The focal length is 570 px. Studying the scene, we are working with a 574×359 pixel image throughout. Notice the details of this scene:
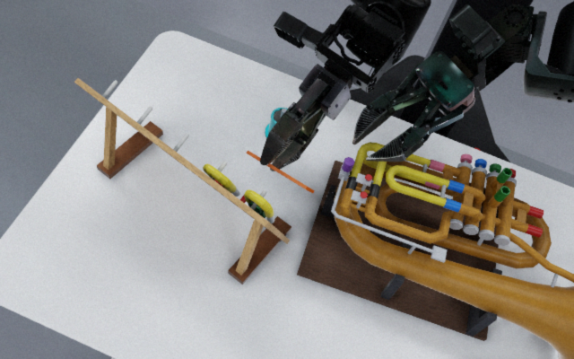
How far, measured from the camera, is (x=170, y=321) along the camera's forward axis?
835 mm

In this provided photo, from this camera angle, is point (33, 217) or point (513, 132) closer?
point (33, 217)

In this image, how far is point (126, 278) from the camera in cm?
86.0

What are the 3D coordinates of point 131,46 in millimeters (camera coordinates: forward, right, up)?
(2128, -584, 500)

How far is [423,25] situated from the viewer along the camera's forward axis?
7.787ft

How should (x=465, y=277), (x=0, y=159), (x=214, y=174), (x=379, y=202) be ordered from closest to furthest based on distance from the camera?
(x=214, y=174)
(x=465, y=277)
(x=379, y=202)
(x=0, y=159)

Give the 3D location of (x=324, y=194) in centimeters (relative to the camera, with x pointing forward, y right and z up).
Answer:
(96.9, 6.4, -2.5)

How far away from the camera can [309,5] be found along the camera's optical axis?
7.720 feet

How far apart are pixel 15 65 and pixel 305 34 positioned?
155.8 cm

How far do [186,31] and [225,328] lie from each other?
1601 mm

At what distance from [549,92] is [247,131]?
19.95 inches

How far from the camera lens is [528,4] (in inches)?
48.87

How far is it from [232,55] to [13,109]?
1.145 m

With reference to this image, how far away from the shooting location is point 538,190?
3.429 ft

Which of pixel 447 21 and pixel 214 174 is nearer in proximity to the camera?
pixel 214 174

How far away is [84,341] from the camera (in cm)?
80.5

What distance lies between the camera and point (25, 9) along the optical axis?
215.8 centimetres
